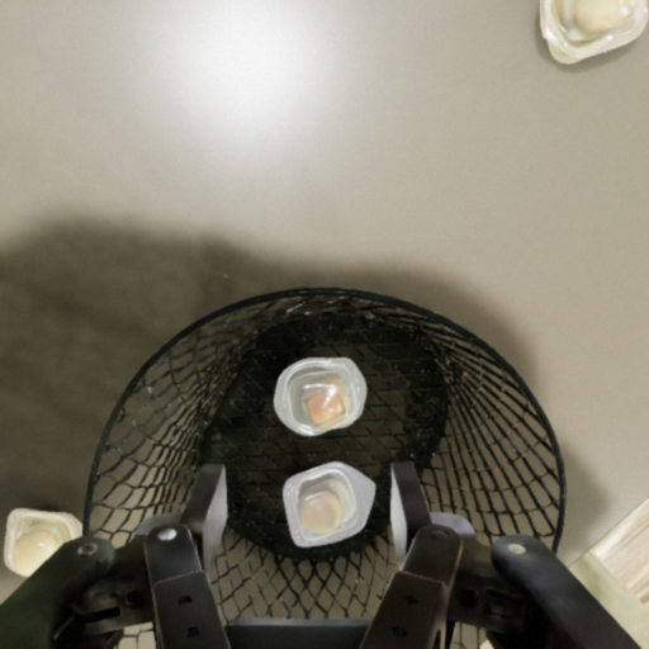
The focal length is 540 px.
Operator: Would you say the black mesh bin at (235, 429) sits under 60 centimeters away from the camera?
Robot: yes
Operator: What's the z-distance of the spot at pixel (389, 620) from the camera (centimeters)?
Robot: Maybe 10.8 centimeters.
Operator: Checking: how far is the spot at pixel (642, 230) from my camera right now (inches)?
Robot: The camera is 10.7 inches from the spot at pixel (642, 230).
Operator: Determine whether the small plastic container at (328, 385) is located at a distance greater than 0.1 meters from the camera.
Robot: yes
